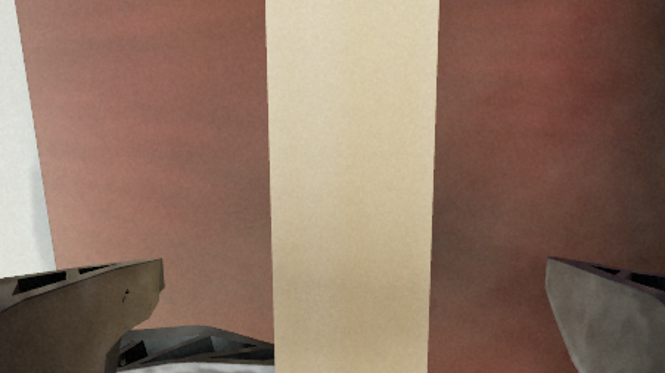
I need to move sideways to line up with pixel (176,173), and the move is 4.5 inches to the left.
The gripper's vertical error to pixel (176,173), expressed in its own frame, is 2.6 inches down.
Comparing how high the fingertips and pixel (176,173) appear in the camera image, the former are lower.
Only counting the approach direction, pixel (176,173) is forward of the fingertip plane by 12.9 inches.
